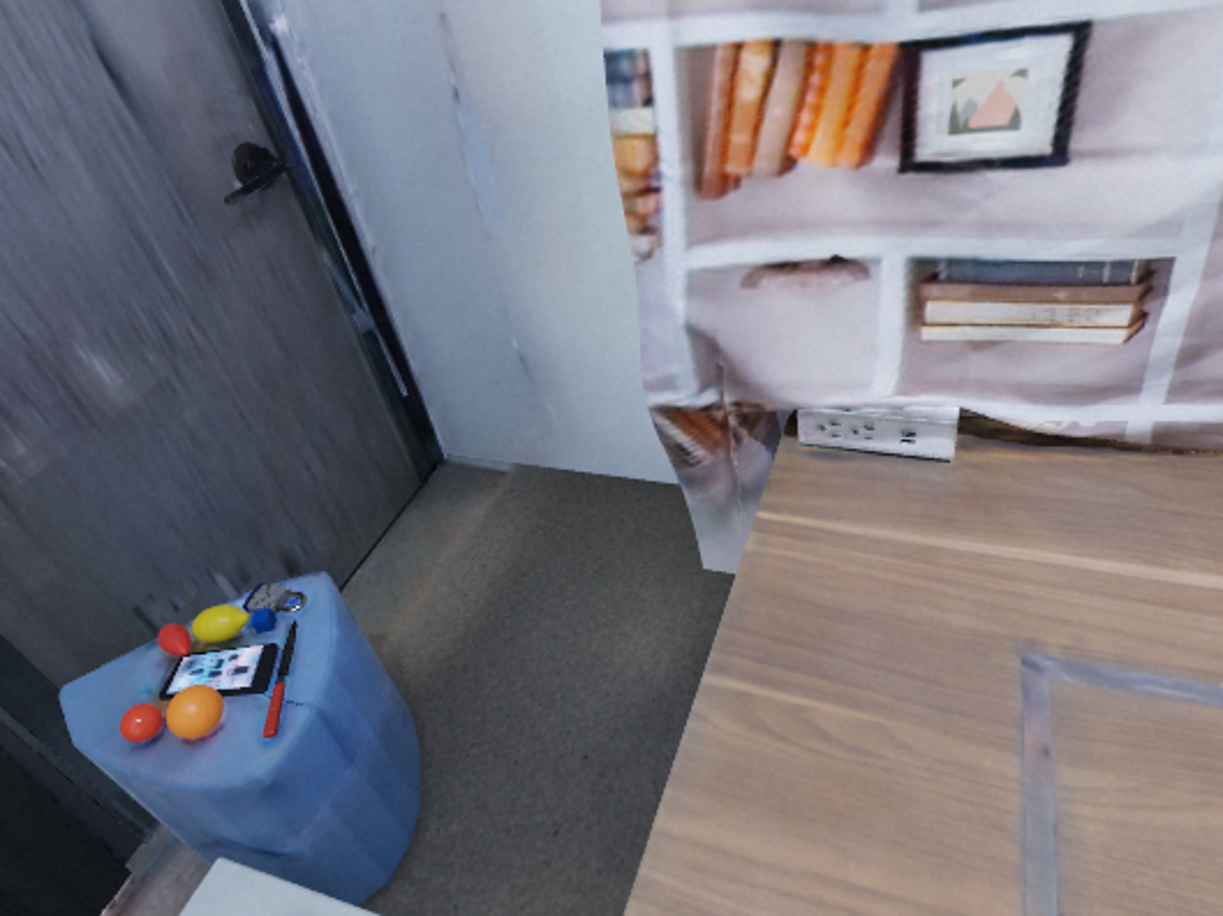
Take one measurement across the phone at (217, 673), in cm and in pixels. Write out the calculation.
Real size ≈ 17.8 cm
Edges: (166, 680), (274, 667)
Size in pixels = sqrt((274 - 166)^2 + (680 - 667)^2) = 109 px
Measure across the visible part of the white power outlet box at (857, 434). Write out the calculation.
Real size ≈ 14.0 cm
Edges: (797, 434), (957, 434)
Size in pixels = 957 - 797 = 160 px
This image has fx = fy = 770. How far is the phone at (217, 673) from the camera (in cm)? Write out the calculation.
Depth = focal length * real size / size in pixels = 770 * 17.8 / 109 = 125.7 cm
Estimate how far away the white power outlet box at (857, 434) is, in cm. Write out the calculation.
Depth = focal length * real size / size in pixels = 770 * 14.0 / 160 = 67.4 cm
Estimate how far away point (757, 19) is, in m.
0.55
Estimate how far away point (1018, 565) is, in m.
0.59
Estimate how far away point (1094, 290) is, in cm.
58.5
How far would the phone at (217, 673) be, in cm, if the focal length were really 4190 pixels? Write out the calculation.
Depth = focal length * real size / size in pixels = 4190 * 17.8 / 109 = 684.2 cm
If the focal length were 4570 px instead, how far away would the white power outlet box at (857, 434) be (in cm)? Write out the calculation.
Depth = focal length * real size / size in pixels = 4570 * 14.0 / 160 = 399.9 cm
